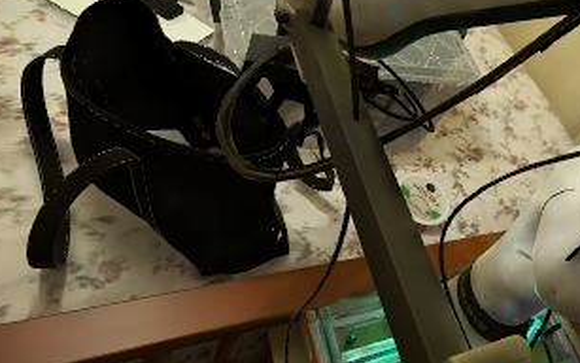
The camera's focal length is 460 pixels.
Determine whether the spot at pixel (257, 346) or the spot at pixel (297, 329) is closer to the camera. The spot at pixel (297, 329).
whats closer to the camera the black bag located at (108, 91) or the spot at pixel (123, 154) The spot at pixel (123, 154).
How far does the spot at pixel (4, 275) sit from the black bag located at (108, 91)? 29.8 centimetres.
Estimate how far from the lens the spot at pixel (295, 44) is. 29.9 centimetres.
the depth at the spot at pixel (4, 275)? 78.8 centimetres.
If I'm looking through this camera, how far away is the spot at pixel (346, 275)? 75.4 centimetres.
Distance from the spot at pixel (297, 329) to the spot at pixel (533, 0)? 61.8 centimetres.
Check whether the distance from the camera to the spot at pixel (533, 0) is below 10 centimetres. No.
